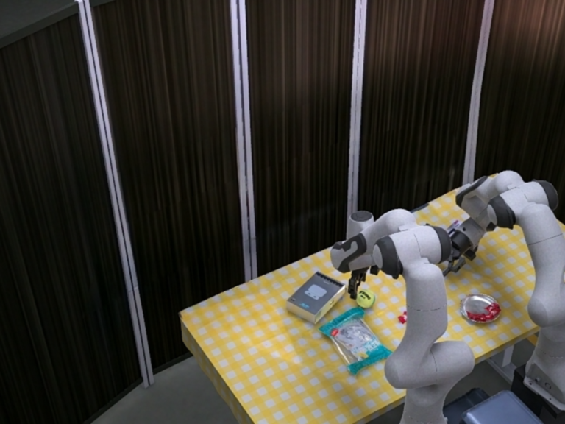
the metal plate @ (472, 303) to the grey box @ (321, 294) straight line (metres) = 0.5
the grey box @ (321, 294) depth from viewpoint (metres) = 3.2
range the point at (410, 394) to the point at (44, 380) (metres) = 1.4
estimated depth of the metal plate @ (472, 303) (metres) = 3.2
the point at (561, 213) camera distance (metres) = 3.9
depth to the point at (60, 372) (metres) = 3.4
Euclidean the point at (354, 377)–the point at (60, 372) (metres) = 1.1
the point at (561, 213) / the point at (1, 397) distance (metres) = 2.4
